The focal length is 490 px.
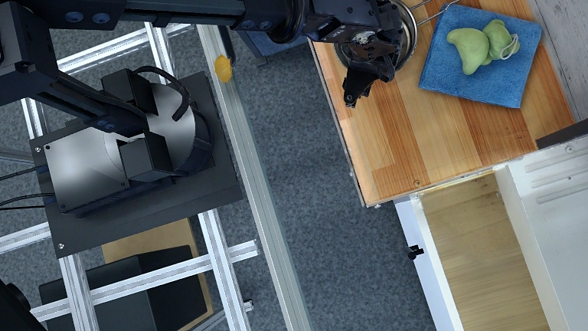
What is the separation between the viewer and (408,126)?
580 mm

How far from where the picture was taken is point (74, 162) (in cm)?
57.8

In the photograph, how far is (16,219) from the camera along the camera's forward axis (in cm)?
130.8

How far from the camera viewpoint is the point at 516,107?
21.89 inches

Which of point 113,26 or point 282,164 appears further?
point 282,164

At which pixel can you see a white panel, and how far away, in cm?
(419, 250), 74.3 cm

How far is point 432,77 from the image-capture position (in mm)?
572

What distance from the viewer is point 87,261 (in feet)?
4.155

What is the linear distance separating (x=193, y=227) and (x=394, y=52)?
89.1 cm

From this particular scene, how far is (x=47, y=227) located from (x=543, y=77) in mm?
655

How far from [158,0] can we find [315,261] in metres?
0.964

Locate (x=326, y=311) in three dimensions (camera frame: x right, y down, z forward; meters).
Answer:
(0.077, 0.346, 1.163)

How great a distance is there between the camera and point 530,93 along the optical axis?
562mm

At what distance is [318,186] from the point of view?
119.2cm

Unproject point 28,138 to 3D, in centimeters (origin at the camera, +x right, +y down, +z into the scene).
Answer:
(-71.6, -7.3, 132.4)

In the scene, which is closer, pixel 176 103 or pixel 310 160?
pixel 176 103

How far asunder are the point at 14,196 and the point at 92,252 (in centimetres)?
27.3

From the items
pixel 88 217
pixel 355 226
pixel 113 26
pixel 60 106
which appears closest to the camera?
pixel 113 26
